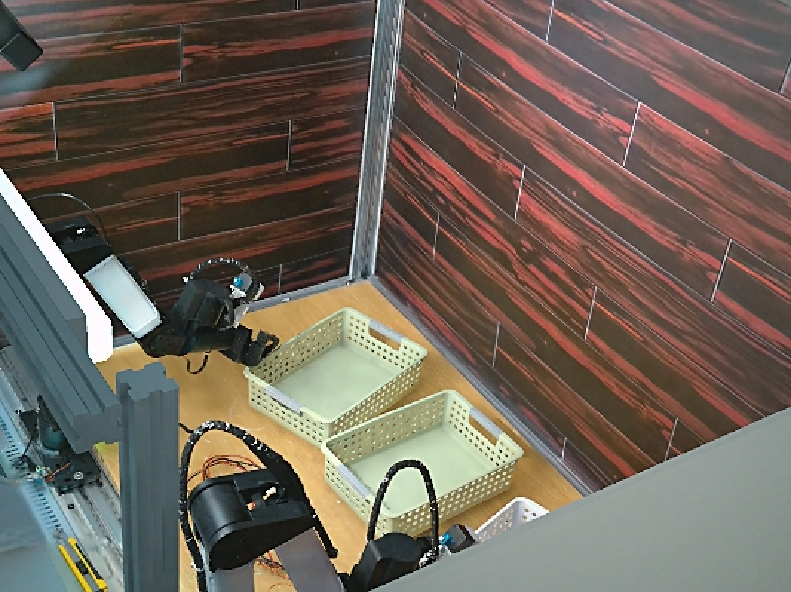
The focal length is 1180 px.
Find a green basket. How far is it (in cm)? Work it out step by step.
Pixel: (316, 398)
Endpoints: (268, 417), (402, 335)
Apparent size = √((402 - 268)² + (417 - 335)²) = 157 px
Actual size ≈ 30.3 cm
Distance from the camera = focal length × actual size / apparent size = 1180 × 30.3 / 157 = 227.7 cm
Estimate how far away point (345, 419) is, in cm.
205.5
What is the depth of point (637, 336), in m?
1.884
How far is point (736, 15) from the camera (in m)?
1.568
